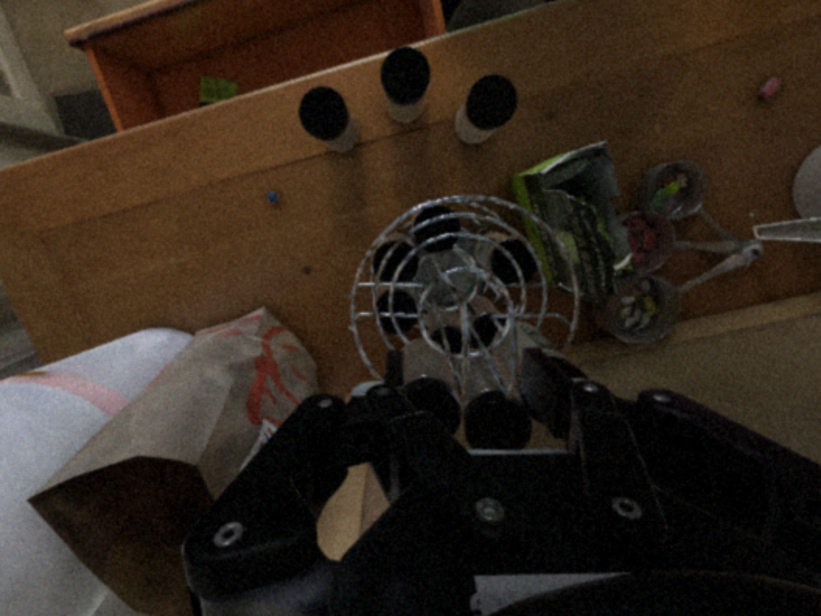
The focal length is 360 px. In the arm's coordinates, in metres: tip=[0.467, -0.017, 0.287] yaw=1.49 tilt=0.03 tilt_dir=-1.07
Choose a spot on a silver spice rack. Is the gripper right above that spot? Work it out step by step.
Silver spice rack: at (442, 285)
Spot straight below the gripper: (426, 265)
Offset right in the picture ≈ 0.020 m
Offset up in the picture ≈ -0.025 m
Picture right, in the arm's axes = (cos(yaw), sin(yaw)) = (cos(1.49), sin(1.49)) = (0.081, 0.997)
Picture up, in the arm's axes = (-sin(yaw), cos(yaw)) = (-0.997, 0.081)
Move = offset right × picture right + offset up × picture up = 0.020 × (0.081, 0.997) + (-0.025) × (-0.997, 0.081) = (0.027, 0.018) m
New position = tip + move = (0.467, -0.017) + (0.027, 0.018) = (0.494, 0.001) m
Length of the move = √(0.027² + 0.018²) = 0.032 m
Lined up (within 0.02 m)? 0.032 ≥ 0.02, so no
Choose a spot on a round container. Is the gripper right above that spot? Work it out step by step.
Round container: at (638, 332)
Spot straight below the gripper: (426, 265)
Offset right in the picture ≈ 0.264 m
Offset up in the picture ≈ -0.088 m
Picture right, in the arm's axes = (cos(yaw), sin(yaw)) = (cos(1.49), sin(1.49)) = (0.081, 0.997)
Picture up, in the arm's axes = (-sin(yaw), cos(yaw)) = (-0.997, 0.081)
Move = offset right × picture right + offset up × picture up = 0.264 × (0.081, 0.997) + (-0.088) × (-0.997, 0.081) = (0.109, 0.256) m
New position = tip + move = (0.467, -0.017) + (0.109, 0.256) = (0.576, 0.239) m
Length of the move = √(0.109² + 0.256²) = 0.278 m
Lined up (within 0.02 m)? 0.278 ≥ 0.02, so no
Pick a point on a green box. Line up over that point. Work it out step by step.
Green box: at (531, 187)
Spot straight below the gripper: (426, 265)
Offset right in the picture ≈ 0.103 m
Offset up in the picture ≈ 0.087 m
Picture right, in the arm's axes = (cos(yaw), sin(yaw)) = (cos(1.49), sin(1.49)) = (0.081, 0.997)
Picture up, in the arm's axes = (-sin(yaw), cos(yaw)) = (-0.997, 0.081)
Move = offset right × picture right + offset up × picture up = 0.103 × (0.081, 0.997) + 0.087 × (-0.997, 0.081) = (-0.078, 0.110) m
New position = tip + move = (0.467, -0.017) + (-0.078, 0.110) = (0.389, 0.093) m
Length of the move = √((-0.078)² + 0.110²) = 0.135 m
Already lined up (within 0.02 m)? 0.135 ≥ 0.02, so no
